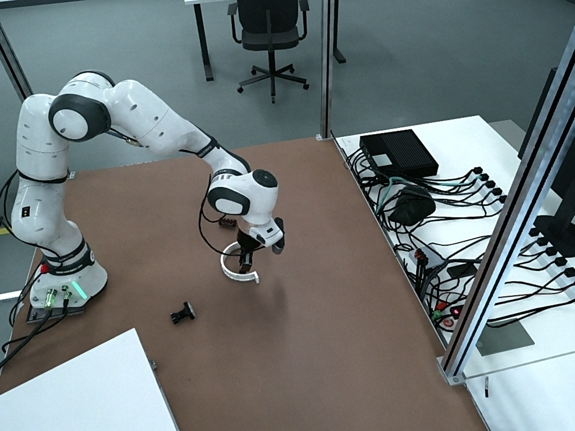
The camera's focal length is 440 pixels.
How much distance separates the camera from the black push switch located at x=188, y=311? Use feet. 4.2 ft
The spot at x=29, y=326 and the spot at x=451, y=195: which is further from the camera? the spot at x=451, y=195
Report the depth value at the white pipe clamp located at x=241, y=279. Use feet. 4.6 ft
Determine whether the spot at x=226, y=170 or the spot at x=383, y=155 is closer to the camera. the spot at x=226, y=170
